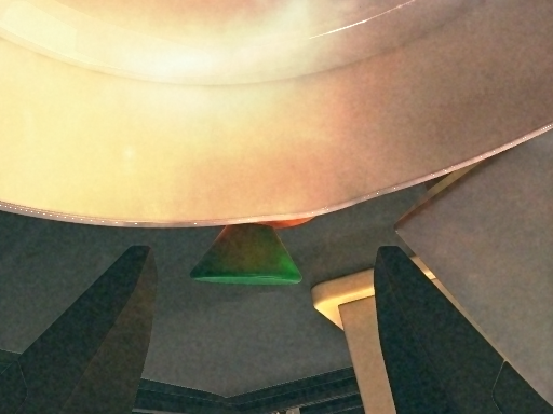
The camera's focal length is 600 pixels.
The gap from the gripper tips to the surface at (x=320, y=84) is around 0.038m.
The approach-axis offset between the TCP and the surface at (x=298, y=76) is 0.010m.
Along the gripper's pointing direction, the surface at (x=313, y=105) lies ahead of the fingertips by 0.006m.
